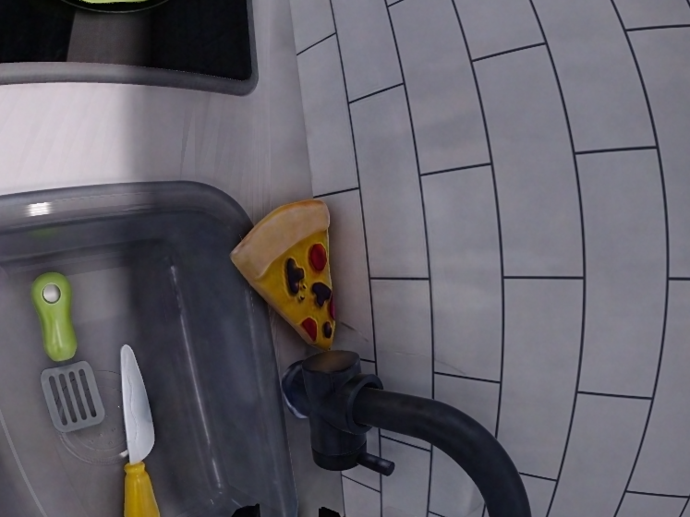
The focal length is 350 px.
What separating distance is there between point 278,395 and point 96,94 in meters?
0.177

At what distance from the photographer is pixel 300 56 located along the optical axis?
0.673ft

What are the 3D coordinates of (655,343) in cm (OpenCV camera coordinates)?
(12.6, 3.1, 10.0)

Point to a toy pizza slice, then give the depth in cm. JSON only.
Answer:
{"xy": [298, 249], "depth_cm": 18.2}

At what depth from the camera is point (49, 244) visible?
0.120 metres

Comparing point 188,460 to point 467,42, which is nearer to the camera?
point 467,42

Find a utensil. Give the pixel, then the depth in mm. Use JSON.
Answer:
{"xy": [137, 407], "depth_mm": 169}

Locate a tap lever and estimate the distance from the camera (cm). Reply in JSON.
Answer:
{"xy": [367, 460], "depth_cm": 16.8}

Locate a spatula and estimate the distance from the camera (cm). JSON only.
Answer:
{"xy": [60, 324], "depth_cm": 13.1}

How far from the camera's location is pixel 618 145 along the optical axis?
0.343 feet

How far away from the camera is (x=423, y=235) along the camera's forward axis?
6.63 inches

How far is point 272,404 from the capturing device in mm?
175

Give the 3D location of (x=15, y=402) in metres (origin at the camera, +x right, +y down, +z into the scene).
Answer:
(-0.175, 0.075, 0.116)

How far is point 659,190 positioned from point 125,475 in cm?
31.0

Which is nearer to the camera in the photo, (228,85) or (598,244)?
(598,244)

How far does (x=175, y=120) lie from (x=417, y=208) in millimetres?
124

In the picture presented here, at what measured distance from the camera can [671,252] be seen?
0.095 m

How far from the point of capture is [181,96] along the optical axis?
0.148 m

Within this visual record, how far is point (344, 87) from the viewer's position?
0.187 m

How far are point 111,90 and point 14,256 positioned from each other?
9.2cm
